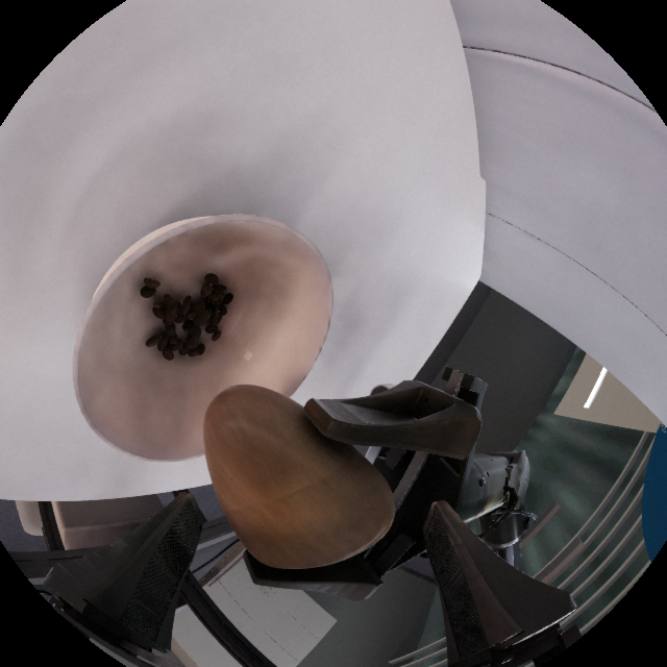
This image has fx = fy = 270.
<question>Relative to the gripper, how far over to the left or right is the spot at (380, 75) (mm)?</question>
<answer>right: 50 millimetres</answer>
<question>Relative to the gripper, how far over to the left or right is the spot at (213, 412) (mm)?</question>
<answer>left: 35 millimetres</answer>
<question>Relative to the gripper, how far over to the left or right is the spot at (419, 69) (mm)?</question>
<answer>right: 95 millimetres</answer>
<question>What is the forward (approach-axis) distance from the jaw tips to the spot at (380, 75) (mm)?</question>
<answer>128 millimetres</answer>
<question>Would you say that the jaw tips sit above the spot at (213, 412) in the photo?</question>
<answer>no</answer>
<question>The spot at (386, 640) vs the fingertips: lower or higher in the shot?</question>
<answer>lower</answer>
